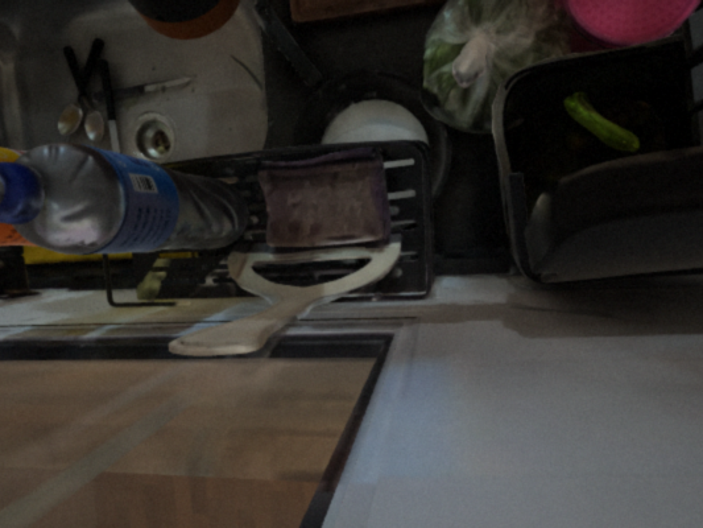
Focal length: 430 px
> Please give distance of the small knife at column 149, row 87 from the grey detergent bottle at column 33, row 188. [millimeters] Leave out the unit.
680
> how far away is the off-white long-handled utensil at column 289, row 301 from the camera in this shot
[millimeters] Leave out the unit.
351
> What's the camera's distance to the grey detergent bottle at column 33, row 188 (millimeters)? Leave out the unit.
219
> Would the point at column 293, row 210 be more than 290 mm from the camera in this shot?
Yes.
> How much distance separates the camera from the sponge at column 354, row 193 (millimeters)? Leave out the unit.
376
